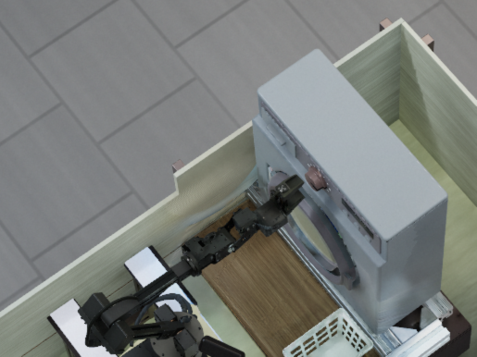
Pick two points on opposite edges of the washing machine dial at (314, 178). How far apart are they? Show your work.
True size ≈ 4.3 cm
Edges: (308, 169), (321, 189)
Size in the image = √((321 - 308)² + (189 - 169)²) = 24 px
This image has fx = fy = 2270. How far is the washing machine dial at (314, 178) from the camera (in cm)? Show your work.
Depth = focal length · true size / size in the image = 2270 · 4.3 / 24 = 406.7 cm
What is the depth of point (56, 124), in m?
5.607
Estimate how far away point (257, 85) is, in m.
5.616
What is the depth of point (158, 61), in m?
5.668
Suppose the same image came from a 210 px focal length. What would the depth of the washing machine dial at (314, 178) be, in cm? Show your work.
Depth = focal length · true size / size in the image = 210 · 4.3 / 24 = 37.6 cm
